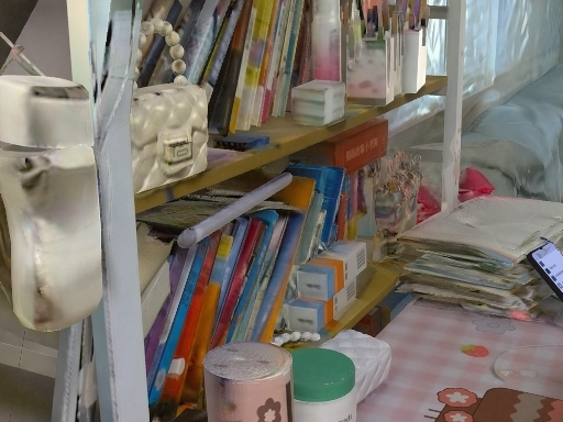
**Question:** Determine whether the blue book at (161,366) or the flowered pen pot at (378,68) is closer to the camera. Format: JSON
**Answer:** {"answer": "blue book"}

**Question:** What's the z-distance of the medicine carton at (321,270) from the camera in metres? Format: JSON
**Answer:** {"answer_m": 1.144}

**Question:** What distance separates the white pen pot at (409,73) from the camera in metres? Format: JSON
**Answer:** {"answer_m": 1.247}

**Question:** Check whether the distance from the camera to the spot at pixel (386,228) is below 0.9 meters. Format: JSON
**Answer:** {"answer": false}

